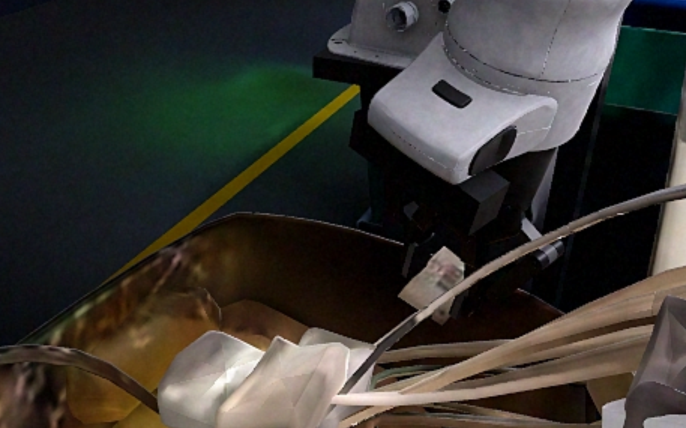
Which object has the greater depth, the point at [329, 66] or the point at [261, 374]?
point at [329, 66]
Work out how far the point at [449, 164] is from the camera's viewpoint. Use cm. Number only.
36.1
Compare the depth of the point at [644, 383] and the point at [333, 350]; which is closer to the camera?
point at [644, 383]
What's the z-distance of the point at [598, 138] from the camera, in cm? Number only.
143.0
